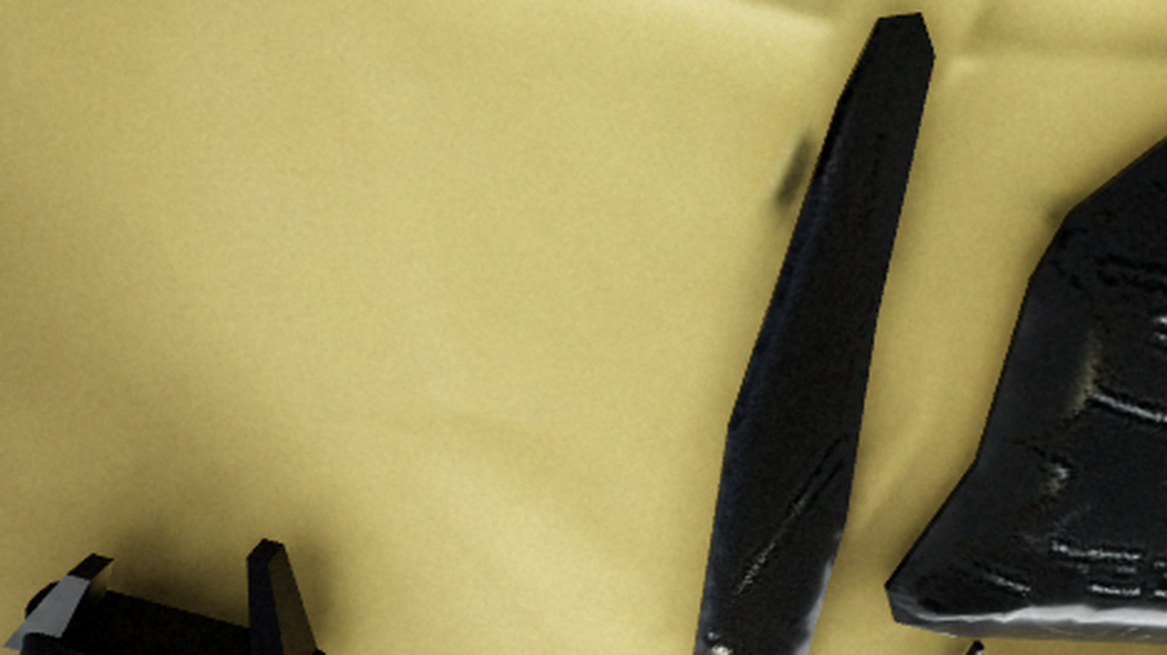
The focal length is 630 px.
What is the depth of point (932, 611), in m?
0.14
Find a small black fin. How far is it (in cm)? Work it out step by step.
Location: (785, 467)
Edges: (747, 362), (866, 385)
Size in pixels = √((866 − 747)² + (385 − 362)²) = 121 px
Actual size ≈ 2.5 cm
Depth = focal length × actual size / size in pixels = 630 × 2.5 / 121 = 13.0 cm
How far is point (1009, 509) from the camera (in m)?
0.13
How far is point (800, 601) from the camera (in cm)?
14.6
